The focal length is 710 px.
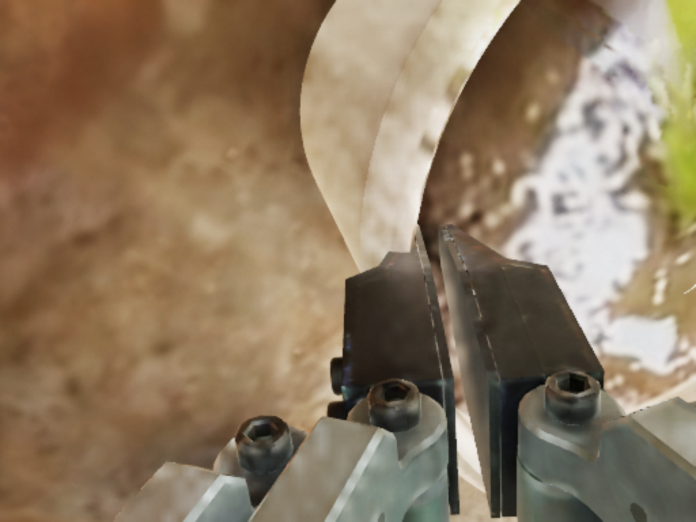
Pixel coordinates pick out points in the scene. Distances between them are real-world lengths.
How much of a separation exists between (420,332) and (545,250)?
0.222ft

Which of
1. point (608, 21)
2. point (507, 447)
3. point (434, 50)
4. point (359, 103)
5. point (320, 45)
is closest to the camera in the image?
point (507, 447)

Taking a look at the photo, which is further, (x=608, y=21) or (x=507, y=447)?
(x=608, y=21)

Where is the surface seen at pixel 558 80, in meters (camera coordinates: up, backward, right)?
(0.033, -0.133, 0.039)

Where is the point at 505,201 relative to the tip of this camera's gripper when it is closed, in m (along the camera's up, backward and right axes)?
(0.007, -0.002, 0.015)

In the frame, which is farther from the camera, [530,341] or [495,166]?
[495,166]

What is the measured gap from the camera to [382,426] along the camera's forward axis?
2.71 inches

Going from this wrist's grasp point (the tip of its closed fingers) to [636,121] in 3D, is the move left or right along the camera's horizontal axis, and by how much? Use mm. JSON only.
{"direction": "right", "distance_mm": 41}

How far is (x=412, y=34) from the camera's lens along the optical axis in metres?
0.134

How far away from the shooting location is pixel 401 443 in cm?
6.7

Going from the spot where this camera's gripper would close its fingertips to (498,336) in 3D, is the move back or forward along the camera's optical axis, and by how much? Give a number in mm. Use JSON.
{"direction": "back", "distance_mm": 53}

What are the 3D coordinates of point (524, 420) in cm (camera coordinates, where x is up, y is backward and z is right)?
(-1.5, -6.9, 1.7)

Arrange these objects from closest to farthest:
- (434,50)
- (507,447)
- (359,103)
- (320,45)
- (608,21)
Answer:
(507,447) < (434,50) < (608,21) < (359,103) < (320,45)

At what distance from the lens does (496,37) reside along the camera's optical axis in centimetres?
12.6

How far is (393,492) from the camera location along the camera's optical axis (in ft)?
0.206

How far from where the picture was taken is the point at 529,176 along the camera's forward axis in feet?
0.456

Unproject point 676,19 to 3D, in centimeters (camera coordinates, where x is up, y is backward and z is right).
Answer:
(4.6, -13.5, 6.2)

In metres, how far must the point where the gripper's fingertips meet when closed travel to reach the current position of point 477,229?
0.011

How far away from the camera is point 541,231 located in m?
0.144

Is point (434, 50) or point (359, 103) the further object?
point (359, 103)

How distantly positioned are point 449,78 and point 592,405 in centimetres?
5.7

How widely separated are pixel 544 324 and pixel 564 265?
0.217 ft

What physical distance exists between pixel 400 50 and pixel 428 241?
3.7cm

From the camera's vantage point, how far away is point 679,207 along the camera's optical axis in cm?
14.5

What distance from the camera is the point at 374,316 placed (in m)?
0.092
